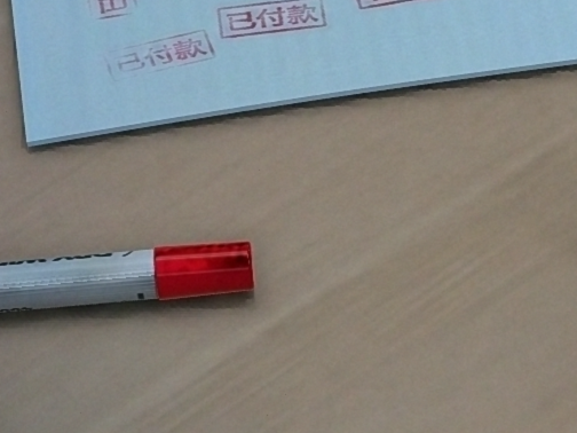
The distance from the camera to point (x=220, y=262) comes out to 4.7 feet.
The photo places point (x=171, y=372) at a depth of 4.7 feet.
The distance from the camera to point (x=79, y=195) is 4.9 feet.
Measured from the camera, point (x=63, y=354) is 4.7 feet away.
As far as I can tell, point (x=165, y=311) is 4.7 feet from the camera.
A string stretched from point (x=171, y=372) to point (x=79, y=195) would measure 0.3 feet.
